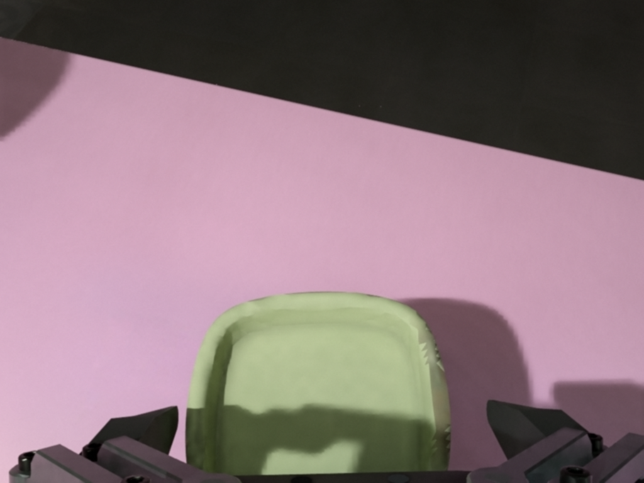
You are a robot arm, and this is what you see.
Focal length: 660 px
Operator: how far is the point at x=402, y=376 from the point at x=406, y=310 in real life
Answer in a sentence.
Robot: The distance separating the point at x=406, y=310 and the point at x=402, y=376 is roughly 0.02 meters.
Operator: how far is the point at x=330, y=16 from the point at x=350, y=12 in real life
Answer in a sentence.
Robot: The distance separating the point at x=350, y=12 and the point at x=330, y=16 is roughly 0.05 meters.
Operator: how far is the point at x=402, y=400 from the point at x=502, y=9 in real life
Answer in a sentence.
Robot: The distance separating the point at x=502, y=9 and the point at x=402, y=400 is roughly 1.59 meters.
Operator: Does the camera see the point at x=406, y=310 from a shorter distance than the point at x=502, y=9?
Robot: Yes.
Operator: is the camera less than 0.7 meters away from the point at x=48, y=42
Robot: No.
